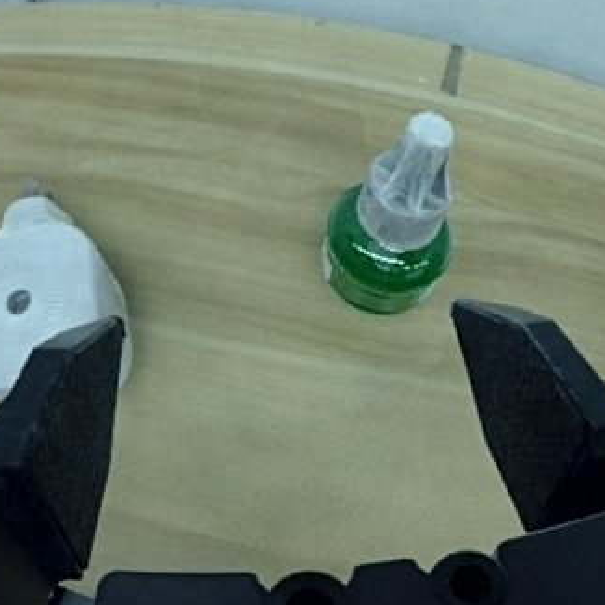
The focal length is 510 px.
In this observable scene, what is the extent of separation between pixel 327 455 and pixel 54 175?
16.7cm

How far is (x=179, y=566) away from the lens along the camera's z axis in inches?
5.90

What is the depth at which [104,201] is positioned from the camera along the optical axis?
0.660 ft

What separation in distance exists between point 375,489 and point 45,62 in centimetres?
26.8

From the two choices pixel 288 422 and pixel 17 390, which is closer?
pixel 17 390

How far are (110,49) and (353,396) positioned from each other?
0.220m

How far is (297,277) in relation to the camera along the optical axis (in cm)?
19.3

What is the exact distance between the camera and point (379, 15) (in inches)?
10.22

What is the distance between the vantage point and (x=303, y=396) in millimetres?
175

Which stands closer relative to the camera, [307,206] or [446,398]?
[446,398]

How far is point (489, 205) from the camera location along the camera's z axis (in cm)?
21.1

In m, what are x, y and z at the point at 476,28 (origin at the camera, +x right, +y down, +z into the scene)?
(0.103, -0.156, 0.253)

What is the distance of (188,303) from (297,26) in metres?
0.171

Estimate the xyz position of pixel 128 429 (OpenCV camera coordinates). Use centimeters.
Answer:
(-6.0, 4.5, 16.7)

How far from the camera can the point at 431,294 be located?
193 mm

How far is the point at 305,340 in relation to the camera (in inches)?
7.21

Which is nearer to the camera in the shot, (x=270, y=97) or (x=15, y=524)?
(x=15, y=524)
